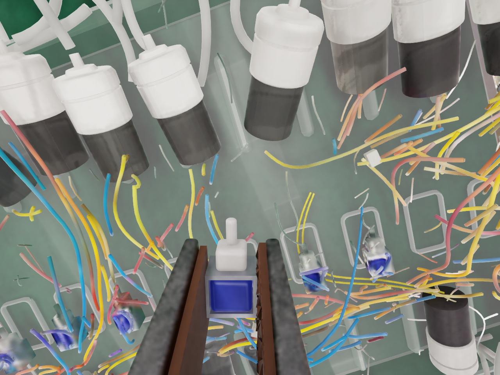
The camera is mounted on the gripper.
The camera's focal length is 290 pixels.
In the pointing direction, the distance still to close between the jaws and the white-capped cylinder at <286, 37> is 5 cm.
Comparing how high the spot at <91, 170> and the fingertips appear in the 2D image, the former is higher.
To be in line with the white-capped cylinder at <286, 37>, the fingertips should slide 2 cm right.
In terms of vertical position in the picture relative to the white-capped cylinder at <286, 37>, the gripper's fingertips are further down.
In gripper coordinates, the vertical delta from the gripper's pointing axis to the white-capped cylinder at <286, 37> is 7 cm up.
